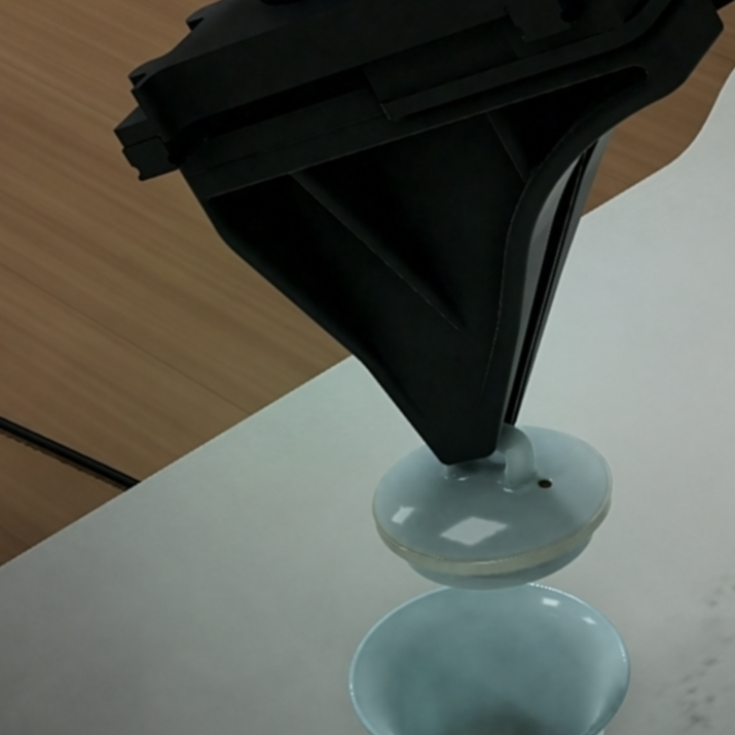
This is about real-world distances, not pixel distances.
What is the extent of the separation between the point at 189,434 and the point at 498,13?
1561 millimetres

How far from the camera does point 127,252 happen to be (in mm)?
2174

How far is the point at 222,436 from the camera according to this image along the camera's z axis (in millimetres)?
700

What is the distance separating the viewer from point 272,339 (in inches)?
81.02

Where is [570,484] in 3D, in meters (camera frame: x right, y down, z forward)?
(0.038, 0.022, 0.522)

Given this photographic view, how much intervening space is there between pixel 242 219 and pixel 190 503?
0.661 ft

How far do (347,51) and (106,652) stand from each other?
9.35 inches

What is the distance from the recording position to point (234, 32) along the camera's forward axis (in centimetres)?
45.2

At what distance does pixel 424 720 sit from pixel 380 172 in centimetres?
14.4

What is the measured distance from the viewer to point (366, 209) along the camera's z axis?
0.48m

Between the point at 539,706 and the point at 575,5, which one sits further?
the point at 539,706

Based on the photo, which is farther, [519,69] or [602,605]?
[602,605]

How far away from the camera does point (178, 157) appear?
46.1 cm

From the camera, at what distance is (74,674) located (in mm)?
631

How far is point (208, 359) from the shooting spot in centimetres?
204.5

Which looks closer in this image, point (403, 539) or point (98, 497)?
point (403, 539)

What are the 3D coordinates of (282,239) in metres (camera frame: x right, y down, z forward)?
(-0.015, -0.023, 0.495)
